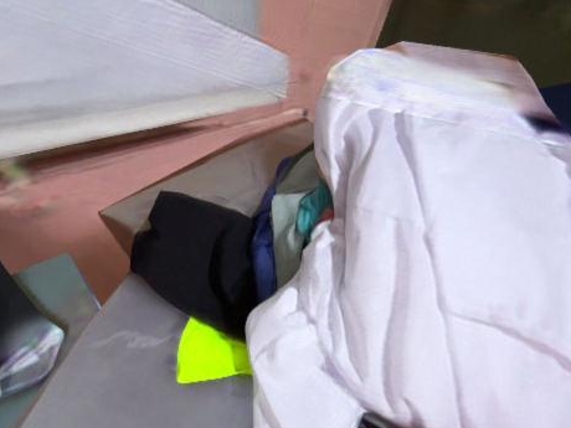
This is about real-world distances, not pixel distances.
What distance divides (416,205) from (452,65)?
0.756 feet

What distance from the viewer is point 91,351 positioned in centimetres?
30.9

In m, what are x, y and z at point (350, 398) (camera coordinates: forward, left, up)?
(0.210, -0.048, -0.139)

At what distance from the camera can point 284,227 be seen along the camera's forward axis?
331mm

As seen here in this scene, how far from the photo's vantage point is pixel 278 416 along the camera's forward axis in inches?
8.20

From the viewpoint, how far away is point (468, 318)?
0.588 ft

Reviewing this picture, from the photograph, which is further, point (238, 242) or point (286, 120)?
point (286, 120)

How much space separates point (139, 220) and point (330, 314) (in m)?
0.36

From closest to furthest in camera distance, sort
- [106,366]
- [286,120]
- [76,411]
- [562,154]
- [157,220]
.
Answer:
1. [562,154]
2. [76,411]
3. [106,366]
4. [157,220]
5. [286,120]

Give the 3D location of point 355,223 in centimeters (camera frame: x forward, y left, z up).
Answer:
(22.1, -5.4, -0.8)

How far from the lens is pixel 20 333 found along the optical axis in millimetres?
327

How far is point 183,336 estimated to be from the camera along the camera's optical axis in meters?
0.32

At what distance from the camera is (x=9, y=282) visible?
37.2 cm

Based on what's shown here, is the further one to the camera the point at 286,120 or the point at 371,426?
the point at 286,120

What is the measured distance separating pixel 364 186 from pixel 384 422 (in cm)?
18.1

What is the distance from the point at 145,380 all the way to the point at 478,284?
0.33 meters

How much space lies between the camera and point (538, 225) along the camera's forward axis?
0.643 feet
